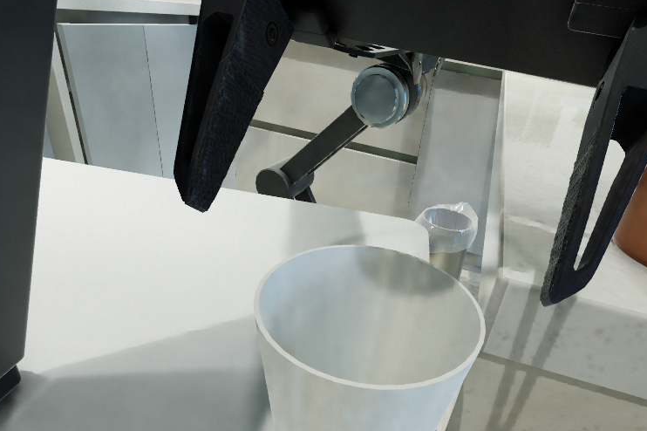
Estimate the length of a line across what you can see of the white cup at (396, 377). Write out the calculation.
True size ≈ 6.4 cm
Edges: (269, 399), (472, 364)
Apparent size = sqrt((472 - 269)^2 + (399 - 364)^2) = 206 px
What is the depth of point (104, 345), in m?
0.227
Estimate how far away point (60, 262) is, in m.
0.283
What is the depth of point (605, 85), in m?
0.106
